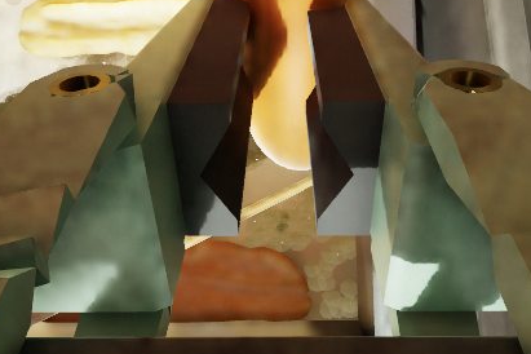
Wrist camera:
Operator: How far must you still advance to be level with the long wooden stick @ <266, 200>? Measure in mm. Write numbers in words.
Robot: One hundred eighty-eight millimetres.
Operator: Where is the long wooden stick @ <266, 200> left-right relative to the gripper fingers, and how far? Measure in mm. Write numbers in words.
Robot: Left nine millimetres.
